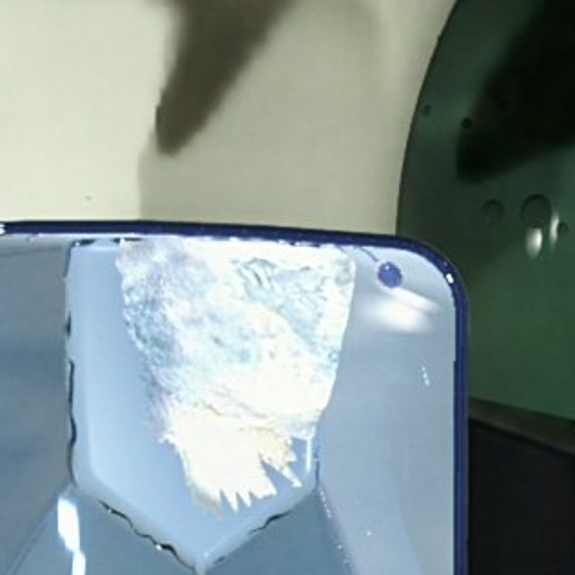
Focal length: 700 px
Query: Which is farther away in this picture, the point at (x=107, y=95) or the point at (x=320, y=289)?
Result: The point at (x=107, y=95)
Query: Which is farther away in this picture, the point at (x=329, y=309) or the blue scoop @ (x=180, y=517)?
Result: The blue scoop @ (x=180, y=517)
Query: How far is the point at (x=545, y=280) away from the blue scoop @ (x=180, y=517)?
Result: 90mm
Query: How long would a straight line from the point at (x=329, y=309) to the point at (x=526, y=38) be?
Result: 75mm
